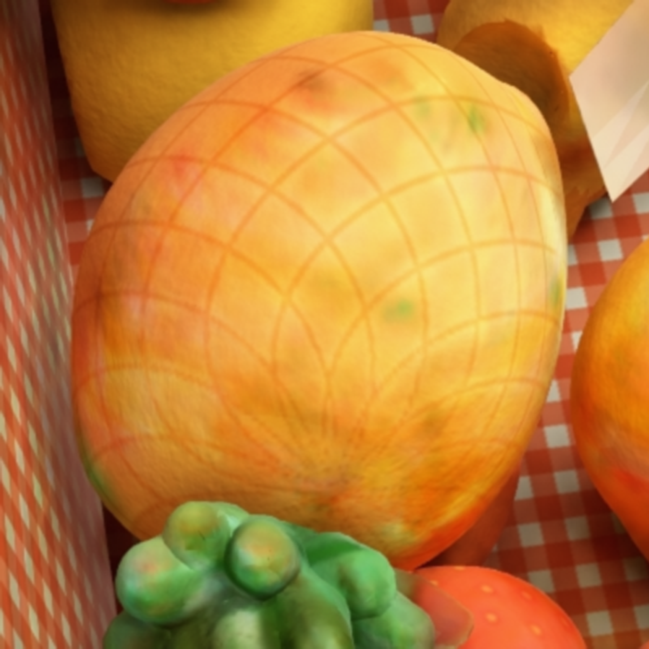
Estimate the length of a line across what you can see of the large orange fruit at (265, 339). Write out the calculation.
Real size ≈ 7.3 cm
Endpoints: (71, 339), (560, 339)
Apparent size = 560 - 71 = 489 px
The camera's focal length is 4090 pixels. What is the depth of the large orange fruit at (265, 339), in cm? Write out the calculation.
Distance from the camera = focal length · real size / apparent size = 4090 · 7.3 / 489 = 61.1 cm
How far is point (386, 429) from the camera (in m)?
0.586
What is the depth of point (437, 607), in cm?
59.2
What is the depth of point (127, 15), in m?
0.676
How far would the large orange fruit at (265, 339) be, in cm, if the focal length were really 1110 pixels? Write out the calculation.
Distance from the camera = focal length · real size / apparent size = 1110 · 7.3 / 489 = 16.6 cm
